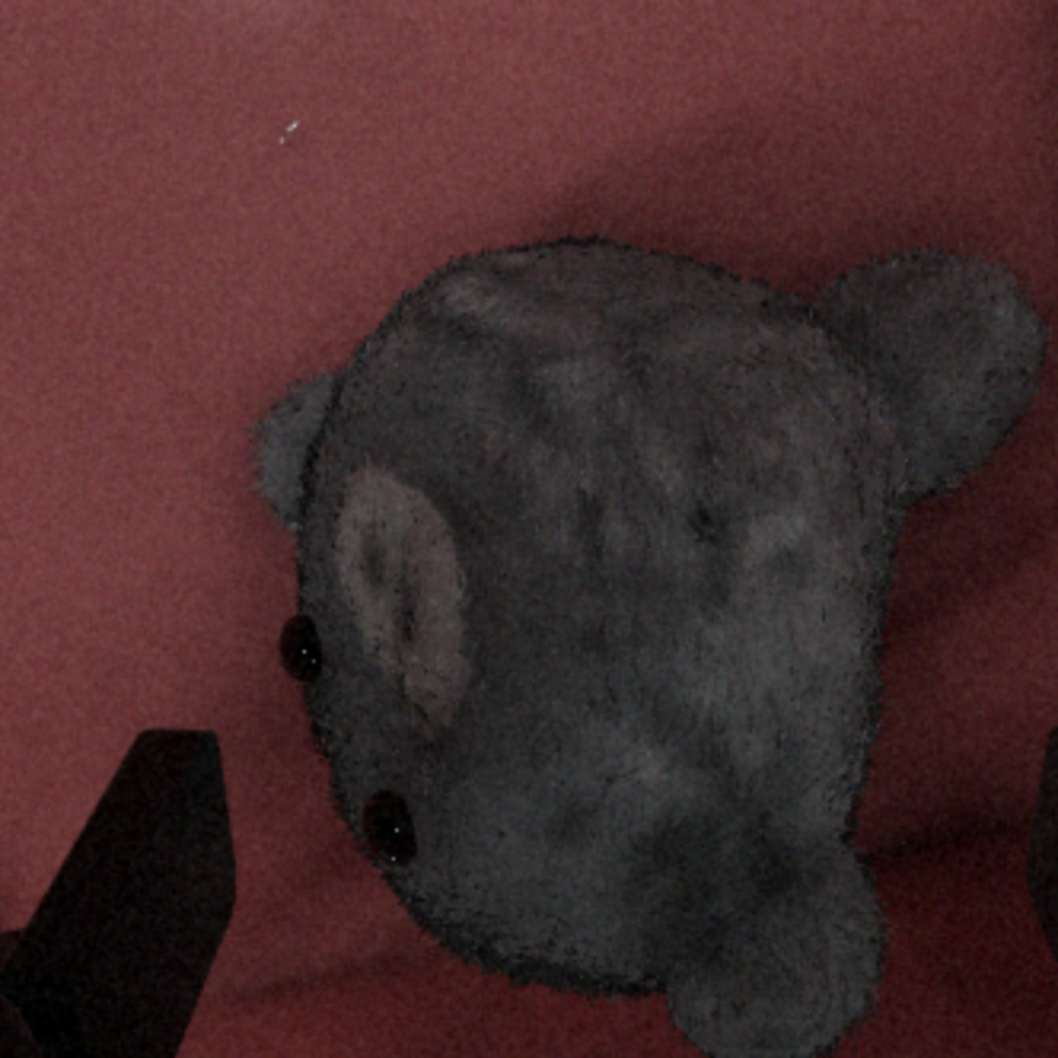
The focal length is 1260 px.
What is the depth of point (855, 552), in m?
0.135
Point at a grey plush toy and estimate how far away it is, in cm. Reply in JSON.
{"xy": [521, 498], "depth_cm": 13.1}
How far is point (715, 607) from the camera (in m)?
0.123
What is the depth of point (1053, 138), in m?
0.180
